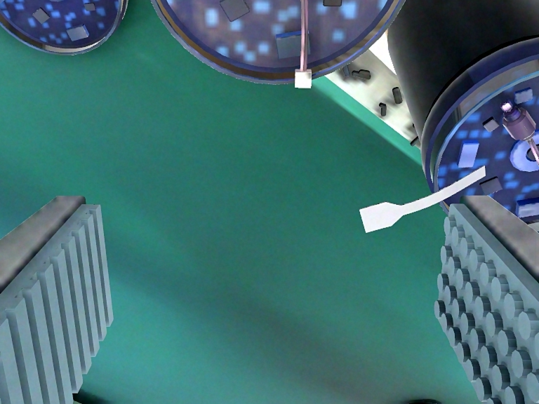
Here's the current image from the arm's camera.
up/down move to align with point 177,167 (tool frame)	Down: 5.5 centimeters.
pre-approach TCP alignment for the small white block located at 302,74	Right: 0.8 centimeters / up: 2.4 centimeters.
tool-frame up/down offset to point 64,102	Down: 1.2 centimeters.
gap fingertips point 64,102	24.9 centimeters.
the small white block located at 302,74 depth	13.9 centimeters.
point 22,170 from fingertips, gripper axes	Left: 15.3 centimeters / down: 5.8 centimeters / forward: 23.8 centimeters.
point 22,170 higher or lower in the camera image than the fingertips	Higher.
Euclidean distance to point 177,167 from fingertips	24.9 centimeters.
